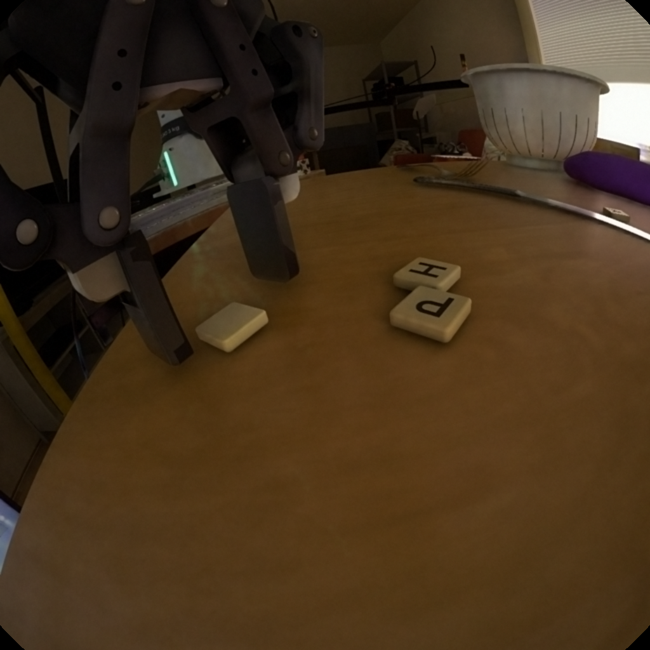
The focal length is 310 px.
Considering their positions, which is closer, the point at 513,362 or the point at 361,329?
the point at 513,362

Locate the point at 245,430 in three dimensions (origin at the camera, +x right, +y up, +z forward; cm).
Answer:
(-1.8, -2.4, 6.4)

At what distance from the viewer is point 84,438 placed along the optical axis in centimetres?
6.7

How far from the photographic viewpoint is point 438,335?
0.08m

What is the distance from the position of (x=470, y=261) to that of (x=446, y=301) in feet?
0.14

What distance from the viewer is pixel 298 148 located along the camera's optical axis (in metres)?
0.10

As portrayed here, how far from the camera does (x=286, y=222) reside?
0.10 m

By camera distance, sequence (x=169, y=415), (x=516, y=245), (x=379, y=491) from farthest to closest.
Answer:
(x=516, y=245) → (x=169, y=415) → (x=379, y=491)

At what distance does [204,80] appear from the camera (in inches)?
2.39

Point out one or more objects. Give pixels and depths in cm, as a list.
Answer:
- blank tile (220, 325): 9.5 cm
- butter knife (563, 206): 16.0 cm
- purple pouch (617, 169): 19.1 cm
- white colander (554, 96): 24.4 cm

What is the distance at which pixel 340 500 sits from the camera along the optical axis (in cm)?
4.7

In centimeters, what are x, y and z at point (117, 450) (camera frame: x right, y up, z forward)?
(-5.5, -3.3, 6.2)

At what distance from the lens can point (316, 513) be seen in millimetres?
46

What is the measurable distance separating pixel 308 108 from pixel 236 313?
78mm

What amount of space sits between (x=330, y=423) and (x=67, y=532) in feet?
0.23

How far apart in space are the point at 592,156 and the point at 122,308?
2.391 feet

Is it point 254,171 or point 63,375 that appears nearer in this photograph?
point 254,171

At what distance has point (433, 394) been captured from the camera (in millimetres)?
64
